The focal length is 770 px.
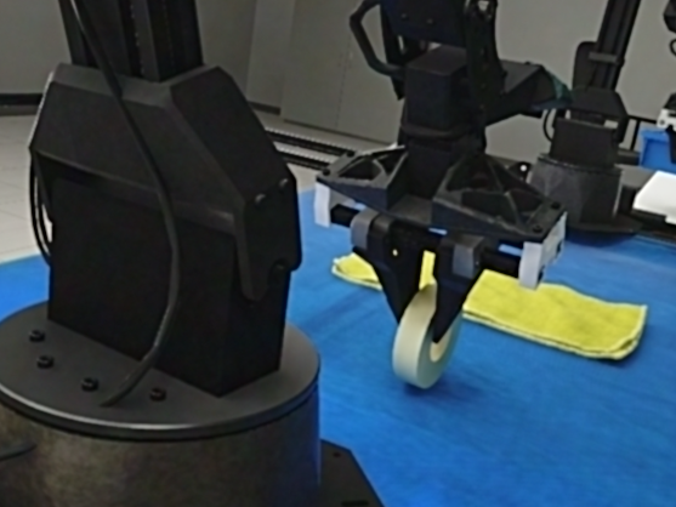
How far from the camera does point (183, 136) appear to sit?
0.753ft

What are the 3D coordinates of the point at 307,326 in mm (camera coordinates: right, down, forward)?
(-24, 59, 621)

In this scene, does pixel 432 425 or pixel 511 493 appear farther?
pixel 432 425

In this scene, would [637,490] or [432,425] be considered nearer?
[637,490]

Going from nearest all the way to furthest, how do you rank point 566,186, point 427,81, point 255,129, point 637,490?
point 255,129
point 427,81
point 637,490
point 566,186

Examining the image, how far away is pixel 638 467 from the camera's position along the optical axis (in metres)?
0.48

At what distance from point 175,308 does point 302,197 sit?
2.708 ft

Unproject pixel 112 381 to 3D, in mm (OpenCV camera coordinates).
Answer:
(-75, 43, 261)

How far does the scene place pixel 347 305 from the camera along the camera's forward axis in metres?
0.68

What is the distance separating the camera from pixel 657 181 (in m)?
1.92

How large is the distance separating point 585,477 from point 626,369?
20.2 centimetres

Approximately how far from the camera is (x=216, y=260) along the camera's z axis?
25.0cm

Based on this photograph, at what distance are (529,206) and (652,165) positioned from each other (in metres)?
1.11

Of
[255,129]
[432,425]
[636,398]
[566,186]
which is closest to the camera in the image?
[255,129]

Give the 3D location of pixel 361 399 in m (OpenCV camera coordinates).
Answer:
(0.015, 0.097, 0.514)

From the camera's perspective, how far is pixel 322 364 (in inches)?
21.95

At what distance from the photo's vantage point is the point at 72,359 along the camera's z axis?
272 millimetres

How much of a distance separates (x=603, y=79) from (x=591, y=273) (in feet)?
1.06

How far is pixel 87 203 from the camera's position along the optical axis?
0.28 meters

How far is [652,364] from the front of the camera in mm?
657

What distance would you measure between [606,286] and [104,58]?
740 mm

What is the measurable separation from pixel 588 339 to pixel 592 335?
0.02 m
